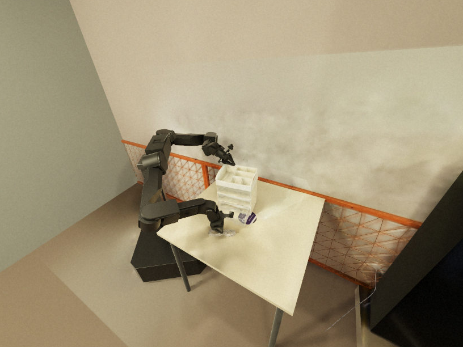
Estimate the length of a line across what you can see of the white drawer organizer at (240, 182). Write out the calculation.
True size ≈ 37.7 cm
Opposite edges: (233, 223), (237, 165)
Size in the image = sqrt((237 - 233)^2 + (223 - 165)^2) = 58 px
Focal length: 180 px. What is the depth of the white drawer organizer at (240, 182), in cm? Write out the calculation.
Distance from the camera = focal length * true size / size in the image = 180 * 37.7 / 58 = 117.0 cm
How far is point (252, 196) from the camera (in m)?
1.143
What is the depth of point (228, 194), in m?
1.160
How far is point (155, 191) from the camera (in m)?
0.913
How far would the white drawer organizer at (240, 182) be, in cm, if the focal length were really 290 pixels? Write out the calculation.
Distance from the camera = focal length * true size / size in the image = 290 * 37.7 / 58 = 188.5 cm
